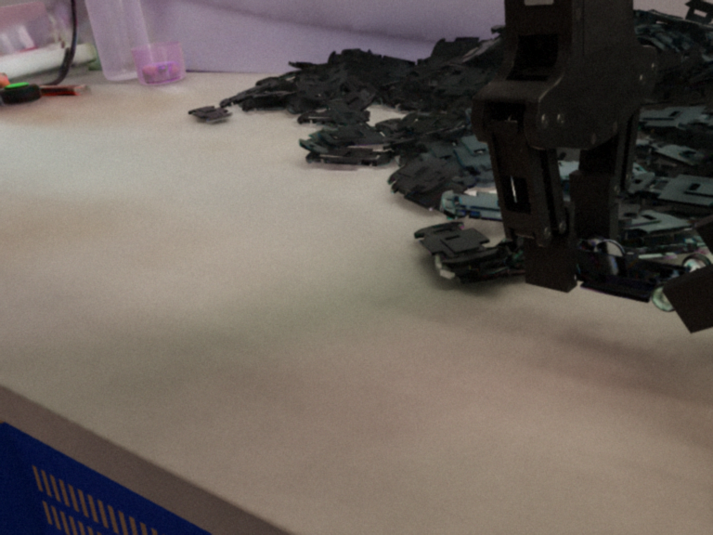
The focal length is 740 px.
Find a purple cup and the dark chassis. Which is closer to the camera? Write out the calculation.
Purple cup: pixel (151, 71), depth: about 96.8 cm
Dark chassis: pixel (451, 239), depth: about 36.8 cm
Depths: 36.8 < 96.8
Closer to the camera: dark chassis
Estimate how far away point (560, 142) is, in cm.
23.6
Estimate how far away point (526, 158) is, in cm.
23.4
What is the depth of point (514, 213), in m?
0.25
